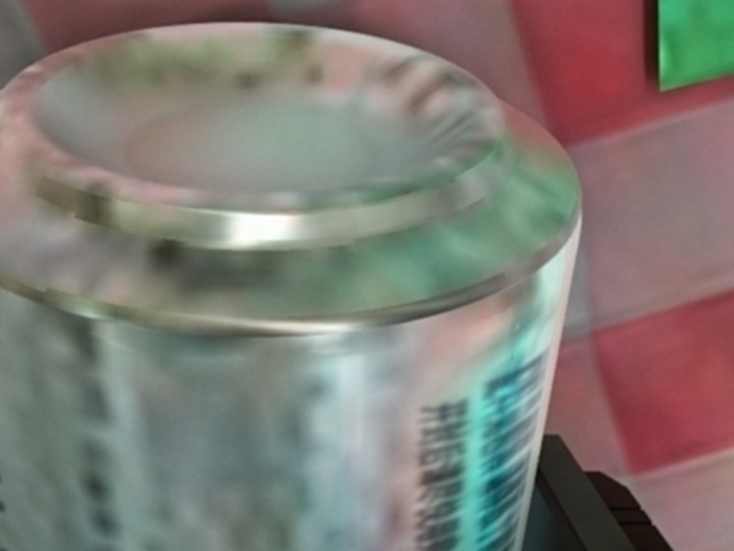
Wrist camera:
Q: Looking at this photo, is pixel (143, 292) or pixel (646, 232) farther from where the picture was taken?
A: pixel (646, 232)
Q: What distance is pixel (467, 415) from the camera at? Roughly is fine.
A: 10 cm
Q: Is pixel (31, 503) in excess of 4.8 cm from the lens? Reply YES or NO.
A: YES
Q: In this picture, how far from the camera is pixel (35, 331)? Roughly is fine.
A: 9 cm
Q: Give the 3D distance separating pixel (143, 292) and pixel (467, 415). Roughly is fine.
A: 3 cm
